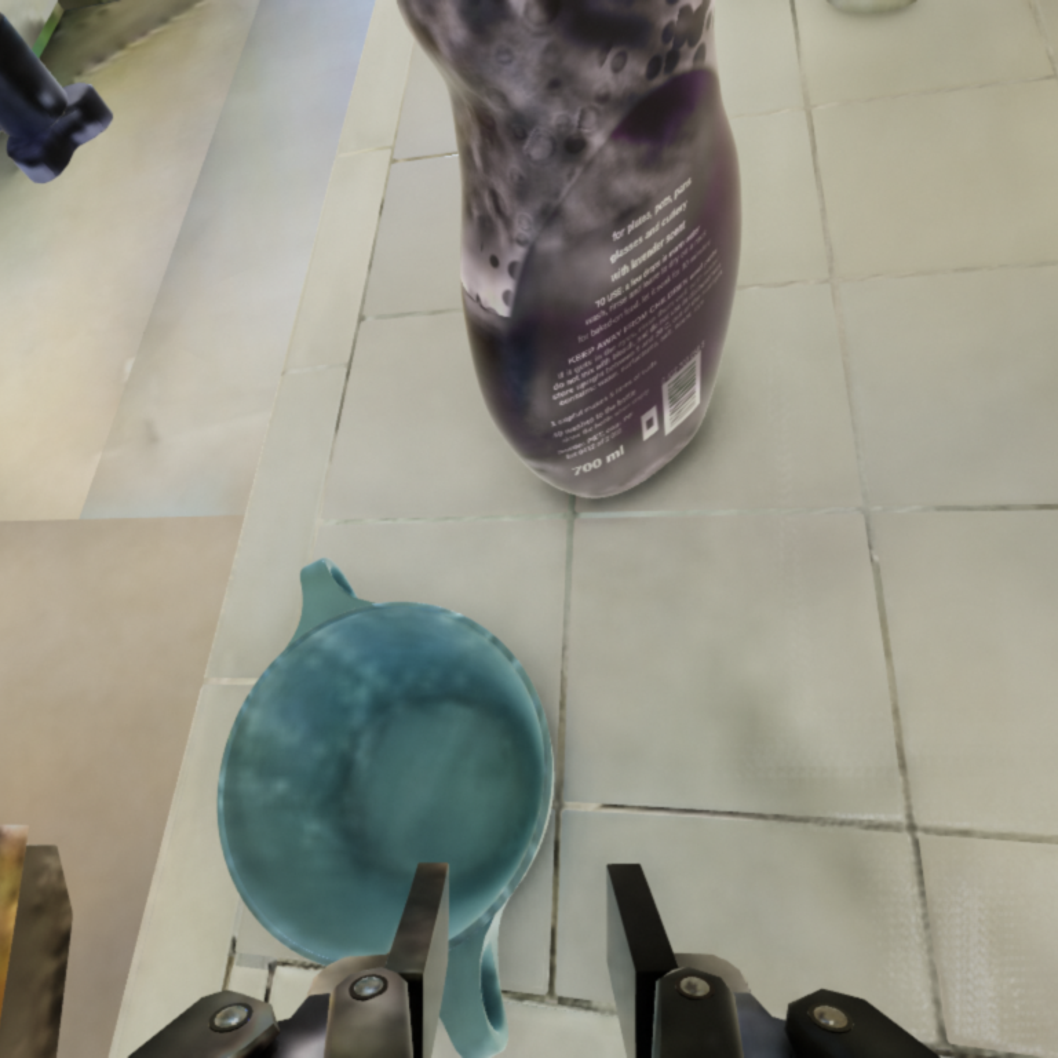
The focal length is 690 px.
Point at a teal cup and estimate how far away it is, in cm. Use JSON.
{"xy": [393, 734], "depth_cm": 25.6}
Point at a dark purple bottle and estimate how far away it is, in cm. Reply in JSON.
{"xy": [631, 84], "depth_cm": 13.5}
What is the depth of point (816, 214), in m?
0.324
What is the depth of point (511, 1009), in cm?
21.8
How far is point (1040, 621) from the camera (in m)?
0.235
